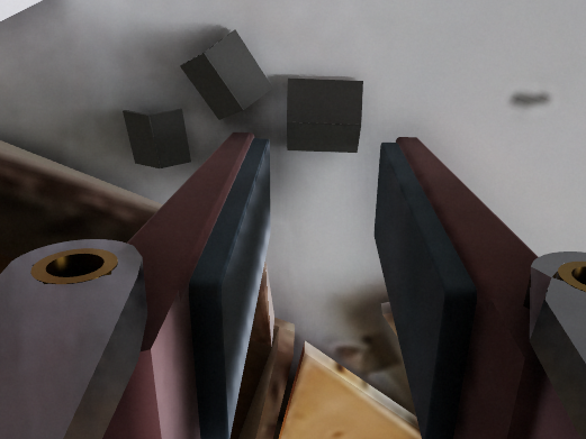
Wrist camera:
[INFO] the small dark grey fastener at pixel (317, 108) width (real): 1.4 cm
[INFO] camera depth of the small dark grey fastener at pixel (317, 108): 10.3 cm
